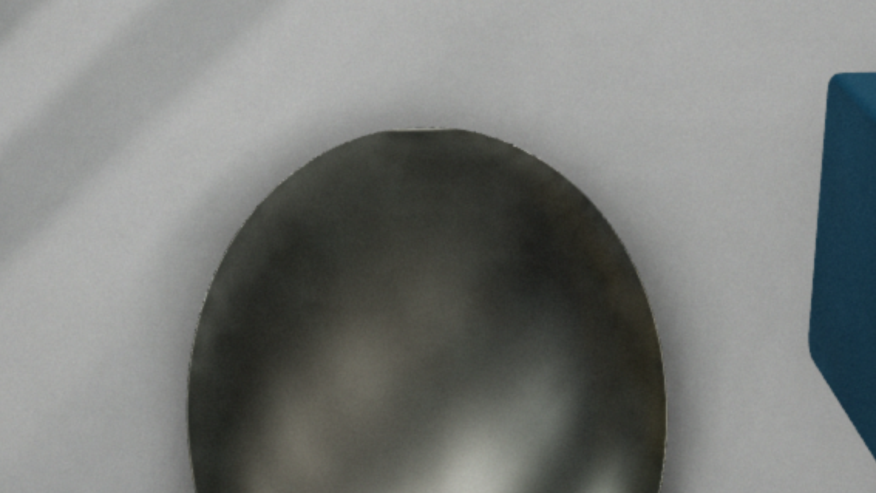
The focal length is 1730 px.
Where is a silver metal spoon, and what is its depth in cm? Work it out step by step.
Position in the image: (353, 427)
Edge pixels: (188, 363), (663, 363)
Span in the image = 663 - 188 = 475 px
Real span ≈ 3.7 cm
Distance from the camera = focal length · real span / span in the image = 1730 · 3.7 / 475 = 13.5 cm
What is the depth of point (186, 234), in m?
0.151
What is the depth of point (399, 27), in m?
0.155
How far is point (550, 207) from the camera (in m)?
0.133
